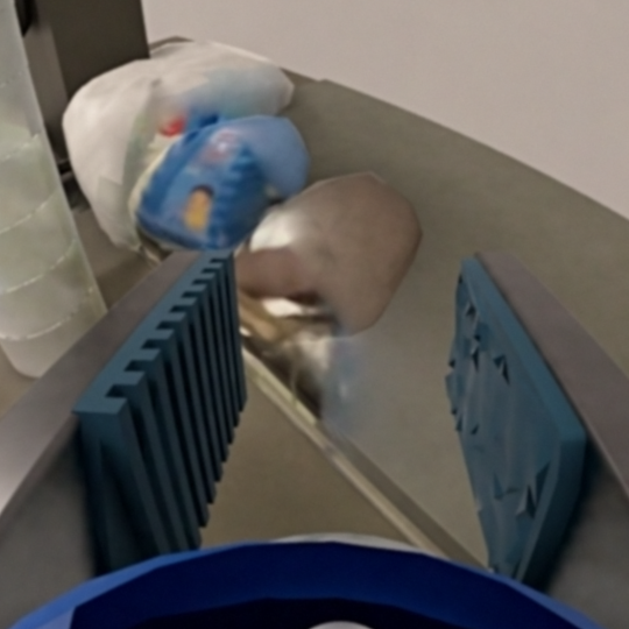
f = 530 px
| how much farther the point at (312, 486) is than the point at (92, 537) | 12.0 inches |
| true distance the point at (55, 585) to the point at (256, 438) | 13.8 inches |
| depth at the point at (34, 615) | 0.6 inches |
